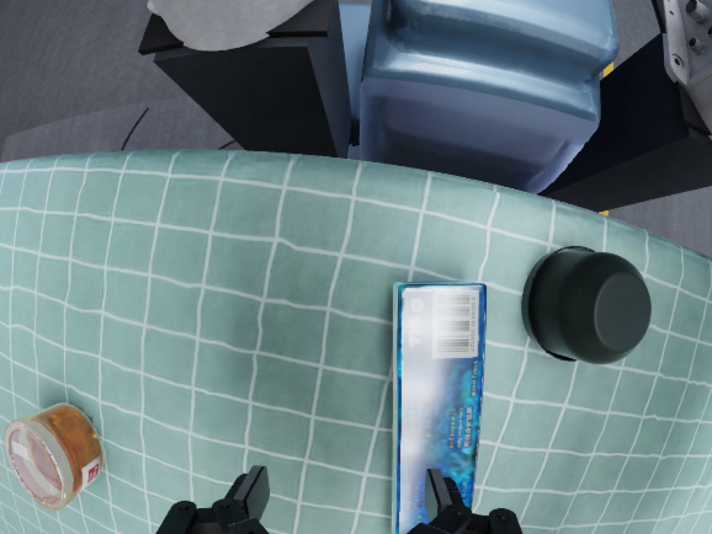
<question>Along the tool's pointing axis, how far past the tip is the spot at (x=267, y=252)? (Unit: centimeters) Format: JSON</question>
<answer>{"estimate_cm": 6.8}</answer>
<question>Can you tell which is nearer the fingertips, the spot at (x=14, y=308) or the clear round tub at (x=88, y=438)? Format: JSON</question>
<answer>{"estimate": "clear round tub at (x=88, y=438)"}</answer>
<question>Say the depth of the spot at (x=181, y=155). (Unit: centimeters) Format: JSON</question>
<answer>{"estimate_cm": 23.7}</answer>
